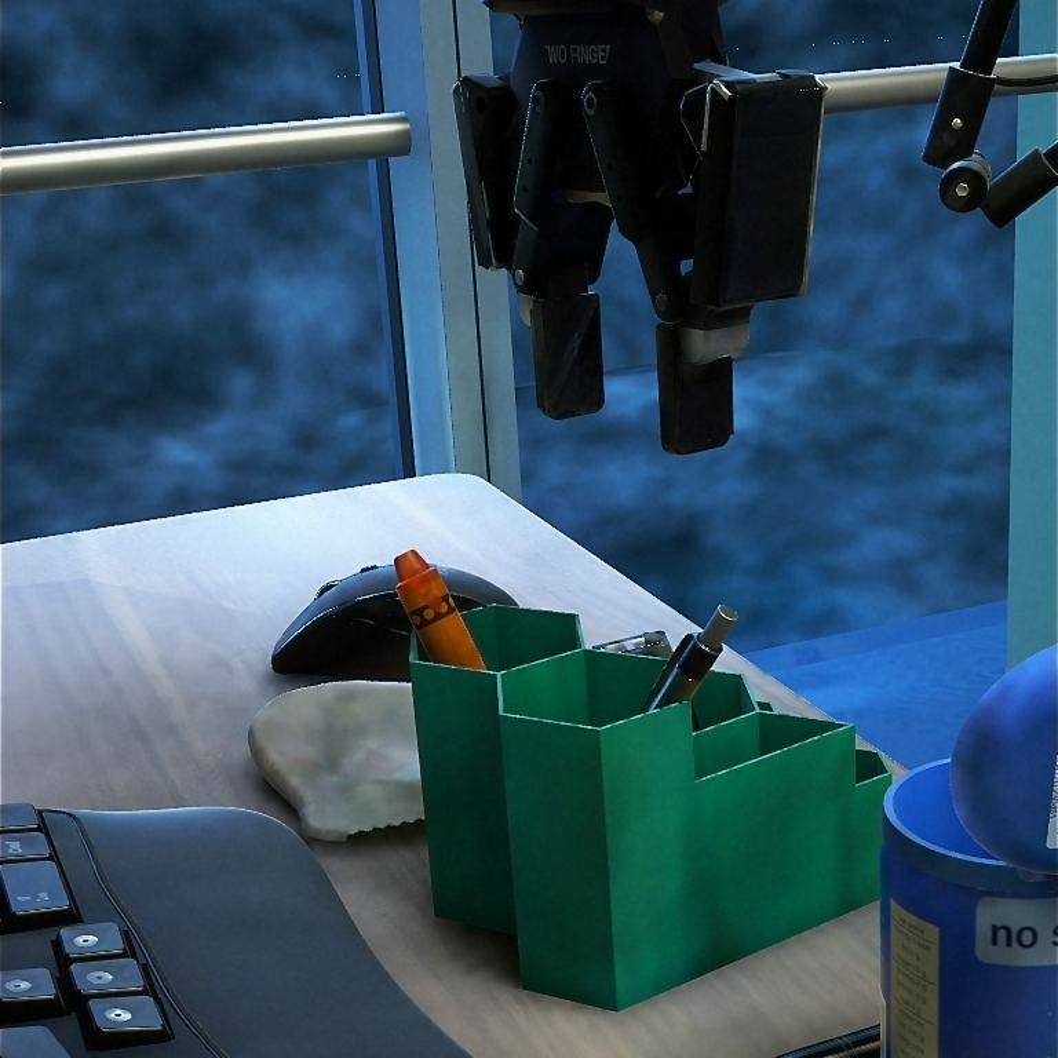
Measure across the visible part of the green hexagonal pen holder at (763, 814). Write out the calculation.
Actual size ~ 10.0 cm
Edge pixels: (615, 1012), (658, 657)
Apparent size = sqrt((658 - 615)**2 + (1012 - 657)**2) = 358 px
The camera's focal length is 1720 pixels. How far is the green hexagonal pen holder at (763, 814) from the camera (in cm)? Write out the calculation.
Depth = focal length * actual size / apparent size = 1720 * 10.0 / 358 = 48.0 cm
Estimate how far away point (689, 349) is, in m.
0.47
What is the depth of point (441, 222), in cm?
145.1
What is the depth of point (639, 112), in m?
0.46
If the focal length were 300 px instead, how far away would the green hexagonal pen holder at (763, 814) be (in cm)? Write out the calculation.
Depth = focal length * actual size / apparent size = 300 * 10.0 / 358 = 8.4 cm
